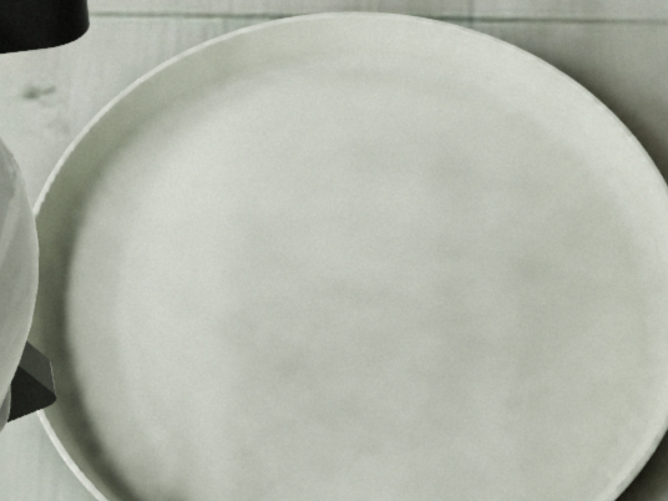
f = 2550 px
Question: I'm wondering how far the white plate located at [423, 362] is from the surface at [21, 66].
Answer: 21.0 cm

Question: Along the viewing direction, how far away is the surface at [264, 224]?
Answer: 98.1 cm

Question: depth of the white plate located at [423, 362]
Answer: 94.9 cm

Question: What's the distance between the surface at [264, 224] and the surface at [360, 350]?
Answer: 6.6 cm

